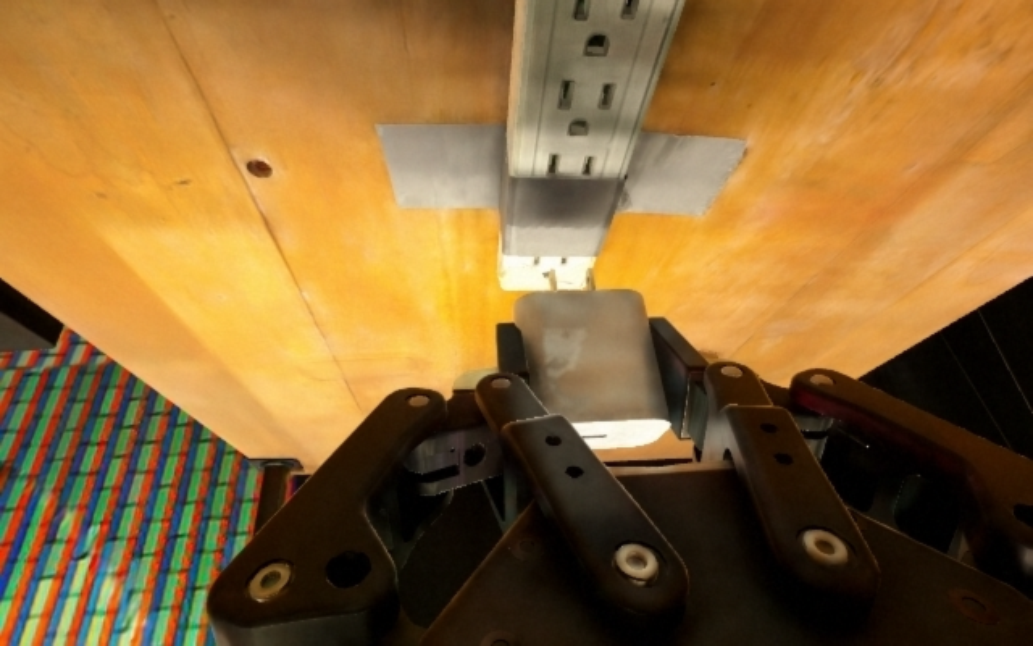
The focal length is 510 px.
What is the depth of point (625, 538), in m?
0.07
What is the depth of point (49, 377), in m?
0.83
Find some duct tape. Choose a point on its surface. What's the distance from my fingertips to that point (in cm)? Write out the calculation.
Where the fingertips would meet: pixel (577, 345), depth: about 16.7 cm
Duct tape: pixel (694, 173), depth: about 22.8 cm
Ahead = object depth - fingertip depth = 22.8 - 16.7 = 6.1 cm
Right of the fingertips: about 5.9 cm
Down from the fingertips: about -7.4 cm
Distance = sqrt(ahead^2 + right^2 + down^2) = sqrt(6.1^2 + 5.9^2 + (-7.4)^2) = 11.3 cm
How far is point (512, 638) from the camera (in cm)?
6.3
